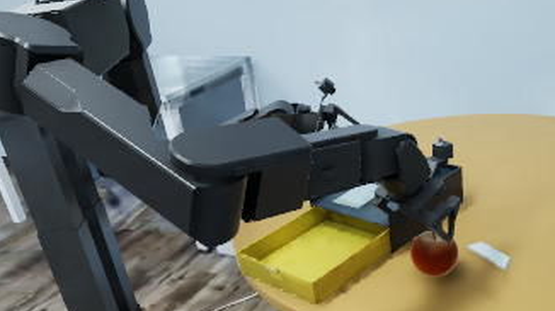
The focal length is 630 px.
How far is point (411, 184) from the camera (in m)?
0.94
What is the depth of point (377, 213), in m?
1.20
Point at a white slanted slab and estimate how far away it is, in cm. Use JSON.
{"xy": [477, 248], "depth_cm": 114.7}
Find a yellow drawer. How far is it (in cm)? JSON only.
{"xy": [307, 262], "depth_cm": 117.8}
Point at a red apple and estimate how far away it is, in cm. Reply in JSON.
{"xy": [424, 247], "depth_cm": 106.2}
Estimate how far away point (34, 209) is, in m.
1.13
